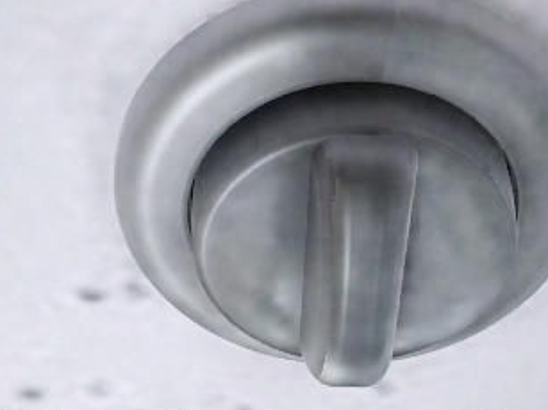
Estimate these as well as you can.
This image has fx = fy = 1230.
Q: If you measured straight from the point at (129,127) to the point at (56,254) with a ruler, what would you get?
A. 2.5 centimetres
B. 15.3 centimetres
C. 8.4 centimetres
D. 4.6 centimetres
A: A
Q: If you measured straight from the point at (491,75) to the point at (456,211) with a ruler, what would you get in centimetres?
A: 1.5 centimetres
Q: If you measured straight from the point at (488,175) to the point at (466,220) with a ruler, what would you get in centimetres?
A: 0.6 centimetres
